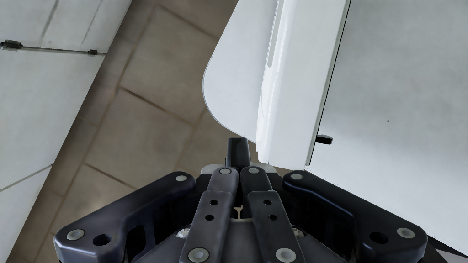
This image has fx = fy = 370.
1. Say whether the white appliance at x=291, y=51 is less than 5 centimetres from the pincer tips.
nope
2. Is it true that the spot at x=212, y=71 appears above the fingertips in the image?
yep
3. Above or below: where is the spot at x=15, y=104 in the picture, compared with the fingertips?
above
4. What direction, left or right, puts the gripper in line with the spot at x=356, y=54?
right
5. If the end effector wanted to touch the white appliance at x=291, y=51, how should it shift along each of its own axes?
right: 3.6 centimetres, then up: 4.5 centimetres, then forward: 6.3 centimetres
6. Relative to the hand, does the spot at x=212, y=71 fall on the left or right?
left
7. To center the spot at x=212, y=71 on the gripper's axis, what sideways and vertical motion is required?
left: 3.5 centimetres, then down: 4.4 centimetres
